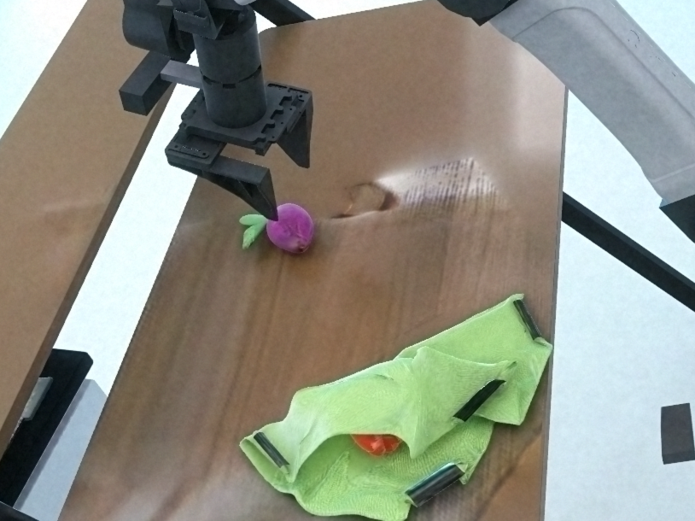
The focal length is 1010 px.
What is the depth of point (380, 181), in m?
1.108
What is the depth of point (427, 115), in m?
1.160
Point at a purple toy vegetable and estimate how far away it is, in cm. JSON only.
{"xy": [287, 231], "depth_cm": 104.2}
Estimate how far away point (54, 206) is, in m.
1.105
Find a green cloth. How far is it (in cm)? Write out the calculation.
Position in the image: (442, 433)
Endpoints: (275, 489), (543, 369)
Size in pixels = √((543 - 275)² + (489 - 369)²) = 294 px
True size ≈ 24.8 cm
Distance = focal length × true size / size in pixels = 1010 × 24.8 / 294 = 85.2 cm
